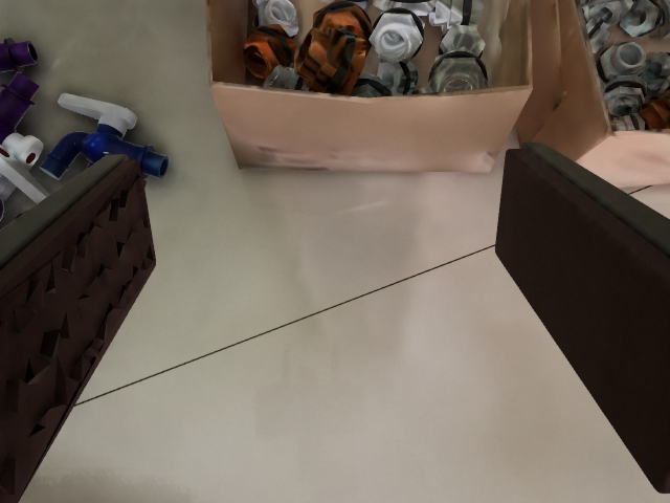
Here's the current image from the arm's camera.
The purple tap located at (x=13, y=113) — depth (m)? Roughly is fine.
0.44 m.
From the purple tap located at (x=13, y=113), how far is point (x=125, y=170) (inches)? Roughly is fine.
17 in.
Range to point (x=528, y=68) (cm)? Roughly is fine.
35 cm.
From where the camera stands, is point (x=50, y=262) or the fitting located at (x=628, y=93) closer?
Point (x=50, y=262).
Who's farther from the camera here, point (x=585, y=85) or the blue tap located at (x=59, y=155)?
The blue tap located at (x=59, y=155).
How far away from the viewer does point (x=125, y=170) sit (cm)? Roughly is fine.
9 cm.
